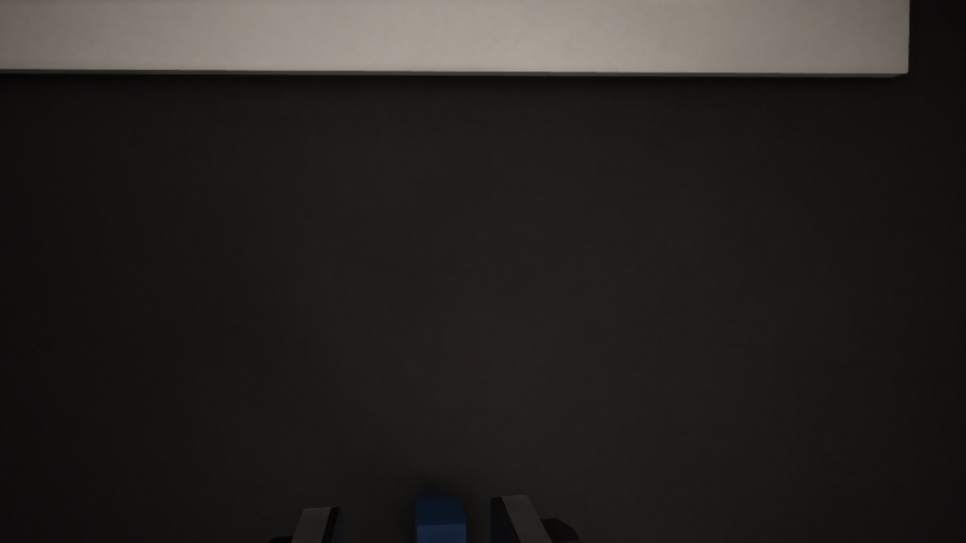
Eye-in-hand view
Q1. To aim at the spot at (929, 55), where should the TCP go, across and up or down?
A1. That's 14.9 centimeters to the right and 11.1 centimeters up.

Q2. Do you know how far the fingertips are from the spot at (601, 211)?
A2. approx 10.9 centimeters

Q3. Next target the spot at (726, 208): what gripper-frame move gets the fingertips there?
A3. It's 8.9 centimeters to the right, 6.7 centimeters up and 6.9 centimeters forward.

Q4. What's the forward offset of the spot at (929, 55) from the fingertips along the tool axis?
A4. 6.9 centimeters.

